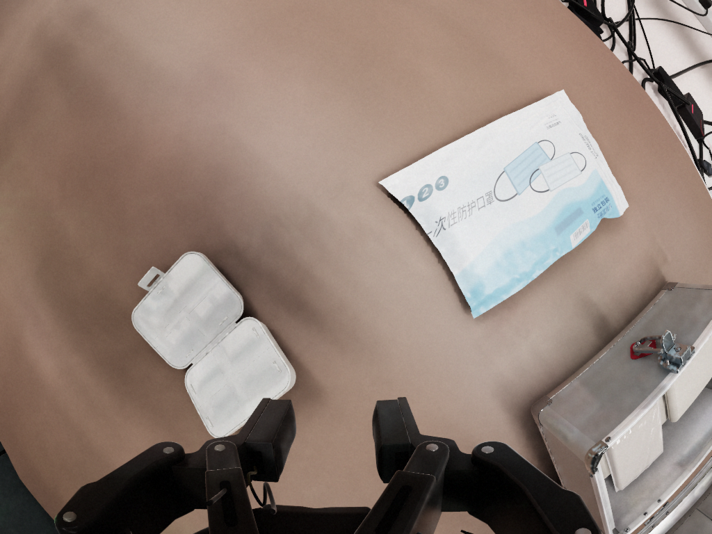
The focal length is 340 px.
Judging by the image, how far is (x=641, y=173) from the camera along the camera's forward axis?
0.973 ft

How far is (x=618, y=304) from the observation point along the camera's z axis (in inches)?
11.77

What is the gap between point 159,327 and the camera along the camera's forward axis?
0.282m

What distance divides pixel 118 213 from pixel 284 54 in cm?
25.0

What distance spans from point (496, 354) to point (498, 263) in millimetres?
93

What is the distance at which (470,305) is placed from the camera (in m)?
0.283

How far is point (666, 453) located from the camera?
0.227 metres

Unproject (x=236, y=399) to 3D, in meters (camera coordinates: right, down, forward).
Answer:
(-0.105, 0.117, 0.269)

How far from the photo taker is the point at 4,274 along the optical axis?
12.26 inches

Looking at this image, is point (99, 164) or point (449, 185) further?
point (99, 164)

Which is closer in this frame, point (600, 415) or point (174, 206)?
point (600, 415)

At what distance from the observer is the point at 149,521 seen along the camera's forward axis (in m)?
0.073

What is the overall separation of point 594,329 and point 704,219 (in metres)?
0.274

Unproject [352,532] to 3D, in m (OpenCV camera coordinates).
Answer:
(-0.001, 0.064, 0.064)

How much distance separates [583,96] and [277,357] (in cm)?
43.3

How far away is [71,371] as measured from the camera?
310mm
